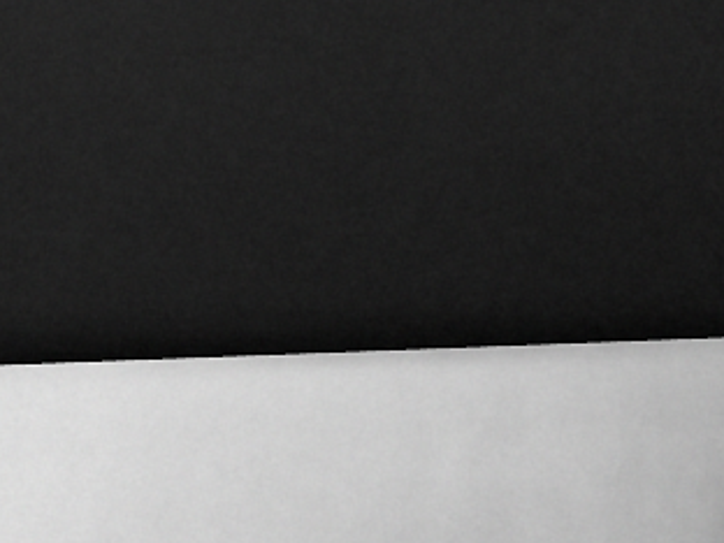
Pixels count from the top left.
[INFO] camera range to the spot at (326, 513) (meters): 0.21
[INFO] depth at the spot at (685, 156) (meters): 0.24
[INFO] the spot at (119, 184) camera distance (meters): 0.24
